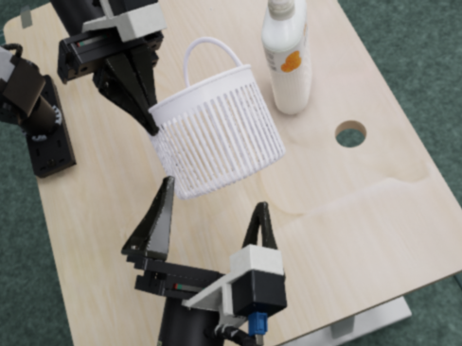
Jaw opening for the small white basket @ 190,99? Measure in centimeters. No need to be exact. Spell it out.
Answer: twelve centimetres
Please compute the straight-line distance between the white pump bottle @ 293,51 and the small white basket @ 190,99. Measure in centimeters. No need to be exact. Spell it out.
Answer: thirty-one centimetres
